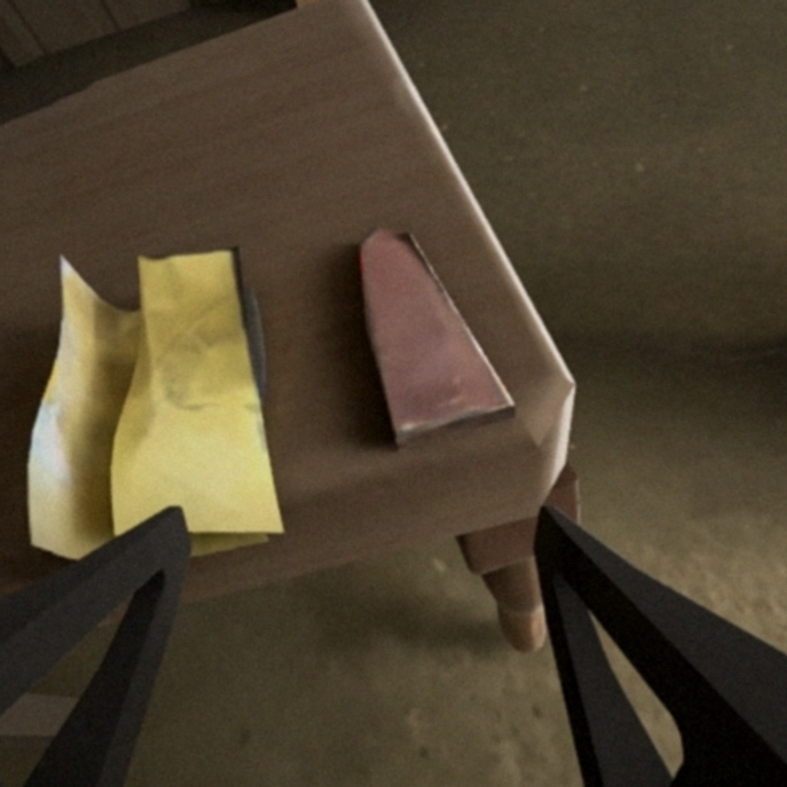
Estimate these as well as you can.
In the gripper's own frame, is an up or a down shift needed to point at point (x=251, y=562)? down
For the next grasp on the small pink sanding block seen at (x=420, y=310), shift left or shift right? right
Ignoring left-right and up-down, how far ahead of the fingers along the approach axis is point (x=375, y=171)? 7.2 in
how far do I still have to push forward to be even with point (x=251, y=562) 2.0 in
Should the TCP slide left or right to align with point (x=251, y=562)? left
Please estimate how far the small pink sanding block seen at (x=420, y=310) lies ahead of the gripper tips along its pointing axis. 3.3 in
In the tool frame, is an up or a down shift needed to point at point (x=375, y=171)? up
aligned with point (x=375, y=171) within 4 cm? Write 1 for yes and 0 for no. 0
